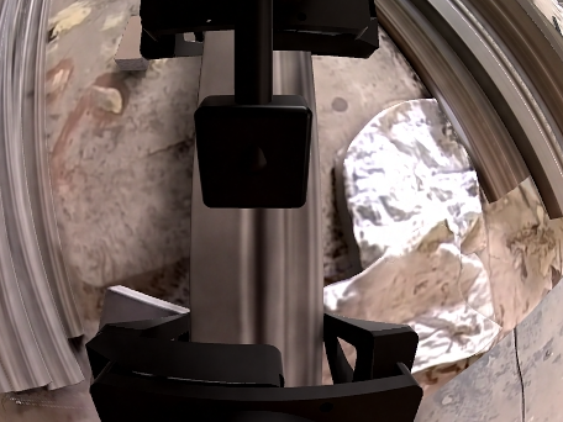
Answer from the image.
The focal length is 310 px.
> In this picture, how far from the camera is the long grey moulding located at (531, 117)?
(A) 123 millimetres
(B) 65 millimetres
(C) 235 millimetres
C
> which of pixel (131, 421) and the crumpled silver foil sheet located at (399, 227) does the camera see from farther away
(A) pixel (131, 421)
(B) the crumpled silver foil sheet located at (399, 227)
B
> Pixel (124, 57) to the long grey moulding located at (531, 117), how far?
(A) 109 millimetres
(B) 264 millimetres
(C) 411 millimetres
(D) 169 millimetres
C
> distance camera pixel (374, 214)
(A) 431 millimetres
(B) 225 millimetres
B
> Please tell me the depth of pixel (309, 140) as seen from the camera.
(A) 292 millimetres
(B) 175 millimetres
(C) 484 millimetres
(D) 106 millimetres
D
